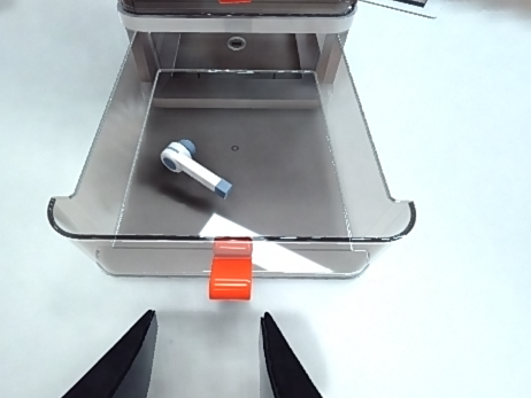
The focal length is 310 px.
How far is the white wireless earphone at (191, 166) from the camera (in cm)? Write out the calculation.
True span ~ 3.8 cm
Edge pixels: (170, 145), (221, 197)
Span in pixels = sqrt((221 - 170)**2 + (197 - 145)**2) = 73 px
Depth = focal length * true span / span in pixels = 310 * 3.8 / 73 = 16.1 cm
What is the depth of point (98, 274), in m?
0.15
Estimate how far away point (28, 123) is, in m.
0.20
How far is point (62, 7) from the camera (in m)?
0.28
